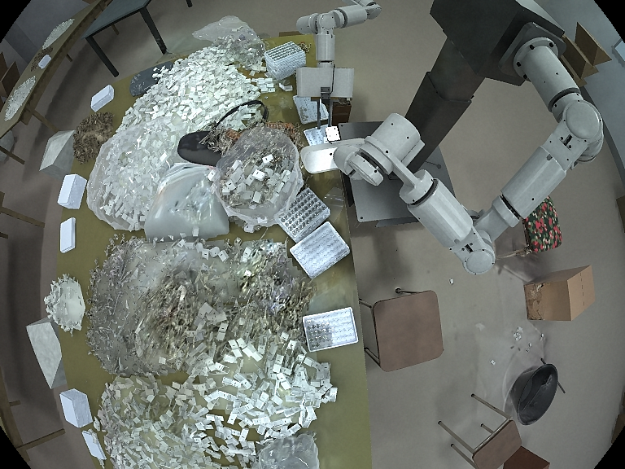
the carton at pixel column 558, row 289 observed depth: 1013mm
the spot at column 495, row 310 observed depth: 1319mm
the spot at column 343, row 129 observed depth: 1275mm
the spot at column 319, row 157 observed depth: 485mm
the spot at column 283, row 69 observed depth: 795mm
the spot at column 149, row 440 observed depth: 505mm
viewer distance to the spot at column 341, row 357: 629mm
camera depth of the spot at column 321, row 384: 603mm
